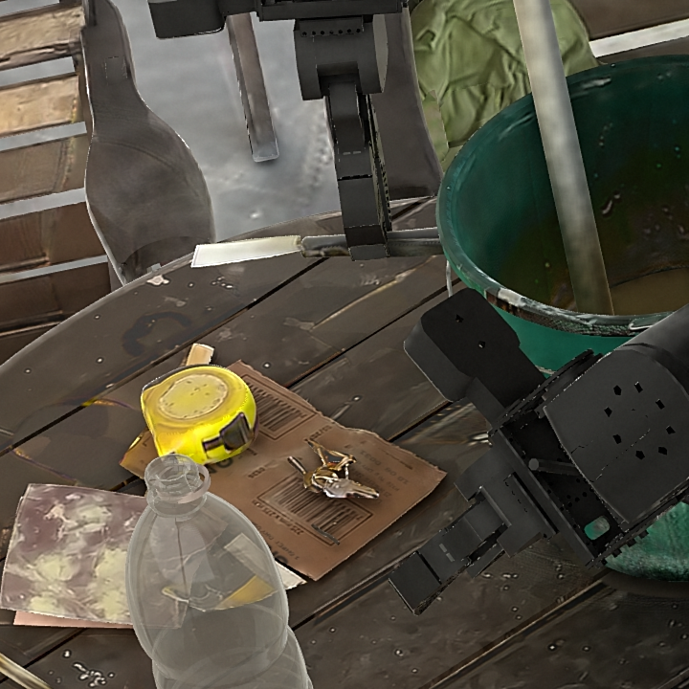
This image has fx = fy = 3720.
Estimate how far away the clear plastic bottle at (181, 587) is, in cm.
212.6
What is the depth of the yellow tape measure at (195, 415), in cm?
260.7
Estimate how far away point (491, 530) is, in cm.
213.7
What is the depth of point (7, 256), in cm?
334.9
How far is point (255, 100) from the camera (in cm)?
402.4
